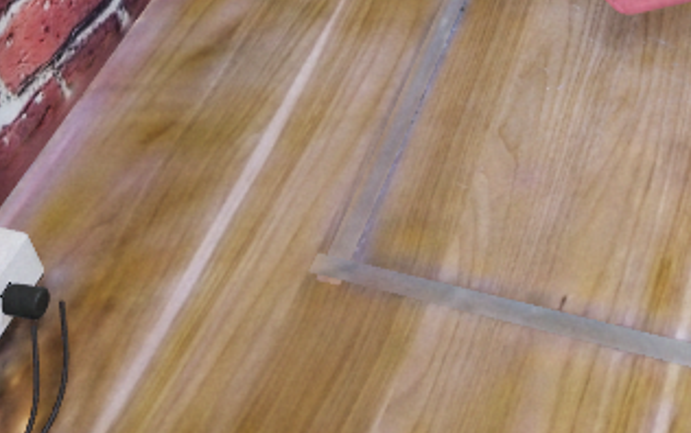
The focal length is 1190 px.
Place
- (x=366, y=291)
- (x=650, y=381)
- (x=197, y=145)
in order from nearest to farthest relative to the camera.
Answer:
1. (x=650, y=381)
2. (x=366, y=291)
3. (x=197, y=145)

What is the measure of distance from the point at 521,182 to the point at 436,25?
7.66 inches

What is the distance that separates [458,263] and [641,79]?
0.24 m

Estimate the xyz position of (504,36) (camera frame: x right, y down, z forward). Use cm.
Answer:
(13.5, -15.3, 100.1)

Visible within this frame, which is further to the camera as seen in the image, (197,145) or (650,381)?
(197,145)

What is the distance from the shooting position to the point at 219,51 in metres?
1.02

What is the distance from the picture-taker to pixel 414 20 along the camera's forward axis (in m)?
1.02

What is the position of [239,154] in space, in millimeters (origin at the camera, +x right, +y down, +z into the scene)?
(-83, -49, 943)

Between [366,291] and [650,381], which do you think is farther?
[366,291]

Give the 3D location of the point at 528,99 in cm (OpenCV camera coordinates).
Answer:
(14.7, -9.4, 94.9)

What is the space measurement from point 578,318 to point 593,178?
0.13 meters

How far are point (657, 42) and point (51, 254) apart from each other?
51.3cm

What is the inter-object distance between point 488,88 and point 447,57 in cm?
5.1

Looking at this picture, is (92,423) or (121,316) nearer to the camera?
(92,423)

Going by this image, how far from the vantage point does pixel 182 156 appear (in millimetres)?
948

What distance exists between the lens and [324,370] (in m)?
0.81

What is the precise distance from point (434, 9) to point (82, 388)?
443 millimetres

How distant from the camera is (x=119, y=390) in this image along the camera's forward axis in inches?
32.04

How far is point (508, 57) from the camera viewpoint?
0.98 m

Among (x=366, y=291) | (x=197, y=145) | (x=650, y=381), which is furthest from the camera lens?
(x=197, y=145)

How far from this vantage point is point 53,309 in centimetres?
86.3

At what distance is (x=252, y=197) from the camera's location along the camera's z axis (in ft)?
2.99

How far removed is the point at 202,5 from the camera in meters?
1.07
